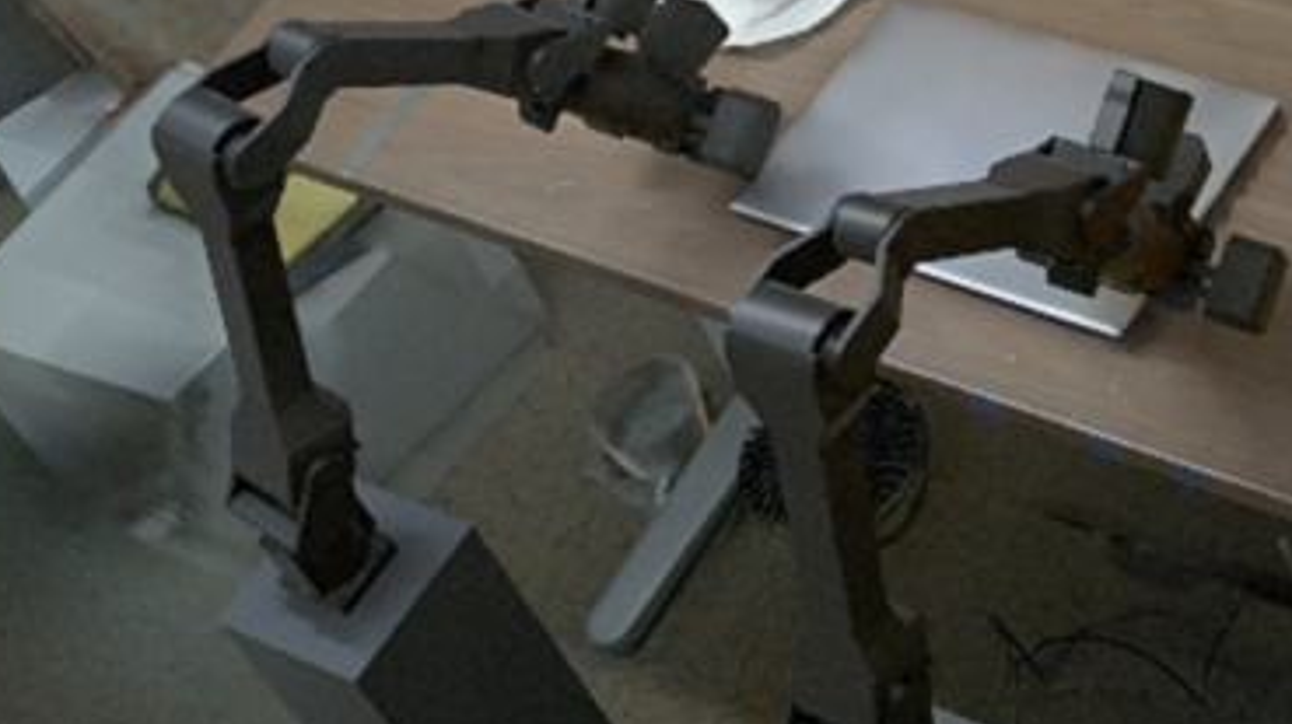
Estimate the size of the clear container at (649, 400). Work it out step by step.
Physical span ≈ 13.7 cm
Opposite edges: (604, 374), (700, 451)
Span in pixels = sqrt((700 - 604)^2 + (451 - 374)^2) = 123 px
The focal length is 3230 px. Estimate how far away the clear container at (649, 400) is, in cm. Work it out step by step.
Distance = focal length * physical span / span in pixels = 3230 * 13.7 / 123 = 359.8 cm
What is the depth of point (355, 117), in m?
2.647
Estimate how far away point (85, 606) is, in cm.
355.0
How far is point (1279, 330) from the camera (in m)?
2.246
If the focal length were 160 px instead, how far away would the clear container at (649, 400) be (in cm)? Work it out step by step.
Distance = focal length * physical span / span in pixels = 160 * 13.7 / 123 = 17.8 cm
